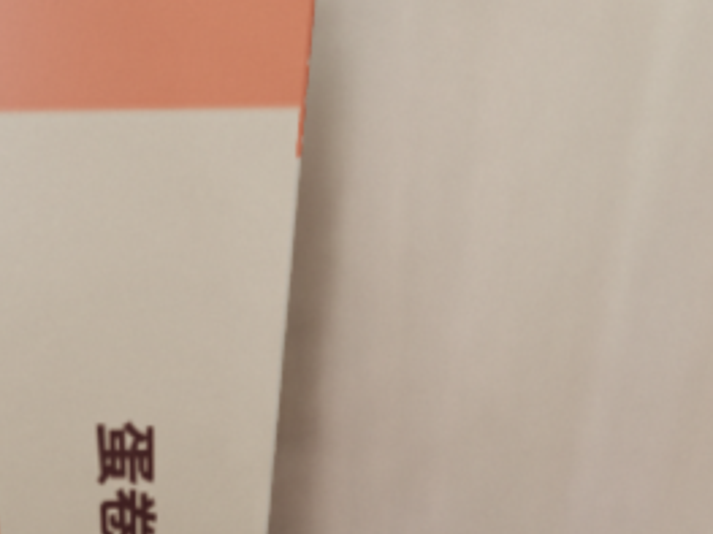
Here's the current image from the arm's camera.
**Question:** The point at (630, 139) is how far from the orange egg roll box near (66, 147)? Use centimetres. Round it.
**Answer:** ~15 cm

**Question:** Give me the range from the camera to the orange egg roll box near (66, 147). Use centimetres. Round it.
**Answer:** ~7 cm

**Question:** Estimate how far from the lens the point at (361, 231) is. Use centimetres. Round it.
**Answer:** ~17 cm

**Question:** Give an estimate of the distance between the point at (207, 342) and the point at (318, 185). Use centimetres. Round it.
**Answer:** ~9 cm

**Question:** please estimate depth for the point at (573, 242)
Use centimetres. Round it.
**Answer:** ~19 cm

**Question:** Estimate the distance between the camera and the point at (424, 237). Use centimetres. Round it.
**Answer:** ~18 cm

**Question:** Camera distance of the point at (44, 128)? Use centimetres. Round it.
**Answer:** ~7 cm

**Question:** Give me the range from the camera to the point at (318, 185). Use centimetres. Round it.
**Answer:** ~17 cm

